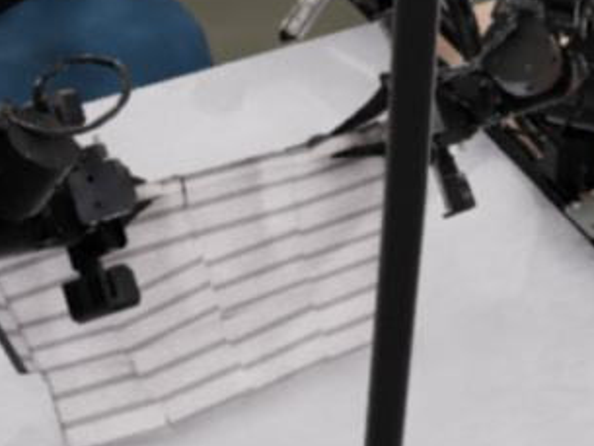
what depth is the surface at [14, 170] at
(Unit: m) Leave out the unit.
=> 1.43
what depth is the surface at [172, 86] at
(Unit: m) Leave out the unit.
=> 2.17
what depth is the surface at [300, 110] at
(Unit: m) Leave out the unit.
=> 2.13
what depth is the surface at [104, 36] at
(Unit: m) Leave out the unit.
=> 2.63
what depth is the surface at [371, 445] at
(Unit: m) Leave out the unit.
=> 0.37
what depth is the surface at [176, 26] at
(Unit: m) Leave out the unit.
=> 2.65
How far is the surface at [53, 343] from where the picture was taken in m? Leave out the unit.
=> 1.71
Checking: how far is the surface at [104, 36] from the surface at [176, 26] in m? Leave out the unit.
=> 0.10
